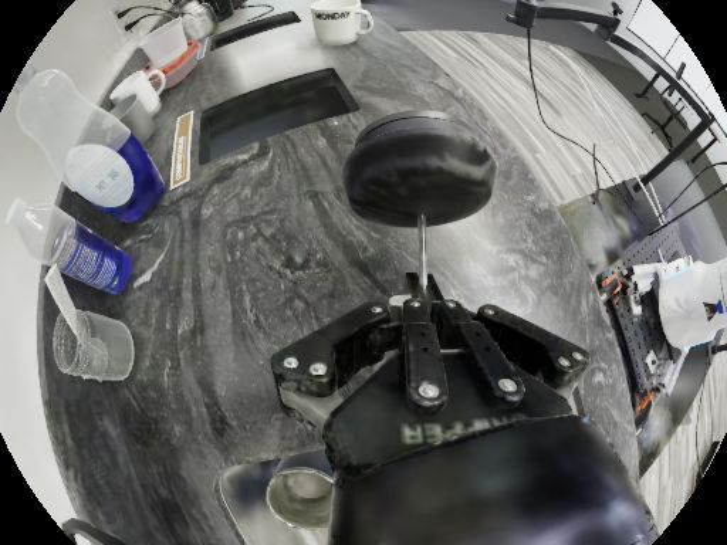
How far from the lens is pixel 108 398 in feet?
0.658

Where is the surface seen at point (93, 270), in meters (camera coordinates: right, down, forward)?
(-0.296, -0.002, 0.194)

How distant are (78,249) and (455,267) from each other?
389mm

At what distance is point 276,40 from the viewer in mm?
427

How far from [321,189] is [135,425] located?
35.3 cm

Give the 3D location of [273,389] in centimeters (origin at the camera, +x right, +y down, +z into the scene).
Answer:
(-8.1, 10.5, 22.1)

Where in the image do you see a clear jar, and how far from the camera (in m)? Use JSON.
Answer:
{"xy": [105, 337], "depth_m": 0.183}

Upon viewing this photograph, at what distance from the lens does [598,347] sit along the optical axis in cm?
22.3

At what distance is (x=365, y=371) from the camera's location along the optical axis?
22.7 cm

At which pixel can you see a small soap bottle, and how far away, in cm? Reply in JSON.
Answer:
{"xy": [104, 266], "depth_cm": 20.9}

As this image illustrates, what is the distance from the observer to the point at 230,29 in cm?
48.9

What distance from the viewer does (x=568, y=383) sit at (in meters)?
0.082

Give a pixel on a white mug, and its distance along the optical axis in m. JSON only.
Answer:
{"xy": [332, 23], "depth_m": 0.348}

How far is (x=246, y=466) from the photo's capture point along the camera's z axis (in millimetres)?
257

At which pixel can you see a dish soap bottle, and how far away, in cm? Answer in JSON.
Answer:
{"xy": [122, 193], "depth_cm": 23.6}

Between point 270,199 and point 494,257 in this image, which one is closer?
point 494,257

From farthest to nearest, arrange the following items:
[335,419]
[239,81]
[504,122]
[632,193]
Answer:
[504,122] → [632,193] → [239,81] → [335,419]

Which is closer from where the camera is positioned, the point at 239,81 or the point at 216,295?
the point at 216,295

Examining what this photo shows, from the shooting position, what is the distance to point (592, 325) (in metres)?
0.231

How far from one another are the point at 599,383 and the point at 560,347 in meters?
0.241

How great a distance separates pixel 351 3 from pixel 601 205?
0.661m
